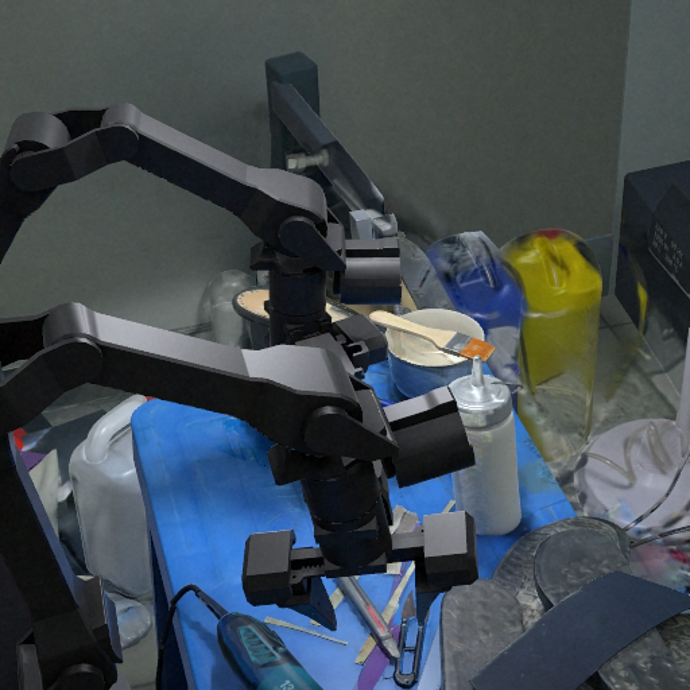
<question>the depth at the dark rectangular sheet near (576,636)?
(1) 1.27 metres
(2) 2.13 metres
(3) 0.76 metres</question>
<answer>1</answer>
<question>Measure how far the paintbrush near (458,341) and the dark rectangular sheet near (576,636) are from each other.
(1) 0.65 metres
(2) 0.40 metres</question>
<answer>2</answer>
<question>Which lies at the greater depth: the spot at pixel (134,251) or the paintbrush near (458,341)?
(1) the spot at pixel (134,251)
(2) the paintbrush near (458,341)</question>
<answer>1</answer>
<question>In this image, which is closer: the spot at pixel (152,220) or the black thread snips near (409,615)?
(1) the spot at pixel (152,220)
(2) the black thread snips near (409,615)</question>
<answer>2</answer>
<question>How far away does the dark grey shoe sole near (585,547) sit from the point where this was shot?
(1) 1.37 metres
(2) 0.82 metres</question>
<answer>1</answer>
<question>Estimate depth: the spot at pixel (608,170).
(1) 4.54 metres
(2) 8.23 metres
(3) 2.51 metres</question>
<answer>3</answer>
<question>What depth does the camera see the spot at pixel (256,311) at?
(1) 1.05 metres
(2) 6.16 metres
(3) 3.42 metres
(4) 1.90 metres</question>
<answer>4</answer>
